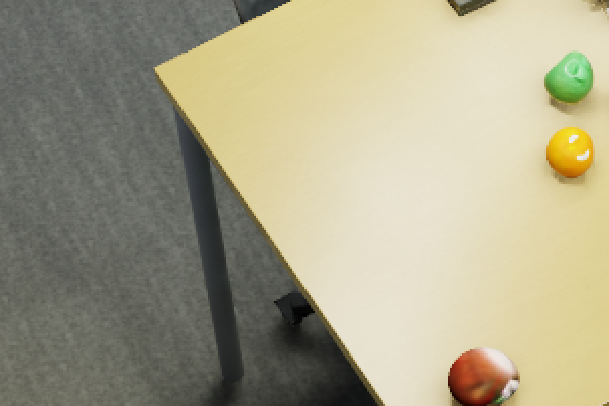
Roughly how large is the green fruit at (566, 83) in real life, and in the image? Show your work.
Real size: about 7.8 cm
Endpoints: (552, 98), (588, 62)
Size in the image = sqrt((588 - 552)^2 + (98 - 62)^2) = 51 px
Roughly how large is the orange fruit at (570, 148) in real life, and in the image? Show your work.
Real size: about 7.6 cm
Endpoints: (570, 127), (570, 177)
Size in the image = 177 - 127 = 50 px
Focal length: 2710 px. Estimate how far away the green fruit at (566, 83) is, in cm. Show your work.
Depth = focal length * real size / size in the image = 2710 * 7.8 / 51 = 414.5 cm
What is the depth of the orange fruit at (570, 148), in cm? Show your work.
Depth = focal length * real size / size in the image = 2710 * 7.6 / 50 = 411.9 cm
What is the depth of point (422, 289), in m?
4.104
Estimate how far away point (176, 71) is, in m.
4.392
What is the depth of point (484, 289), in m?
4.092
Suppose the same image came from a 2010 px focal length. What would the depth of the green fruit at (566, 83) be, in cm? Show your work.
Depth = focal length * real size / size in the image = 2010 * 7.8 / 51 = 307.4 cm
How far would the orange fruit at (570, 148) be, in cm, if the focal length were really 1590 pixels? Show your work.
Depth = focal length * real size / size in the image = 1590 * 7.6 / 50 = 241.7 cm
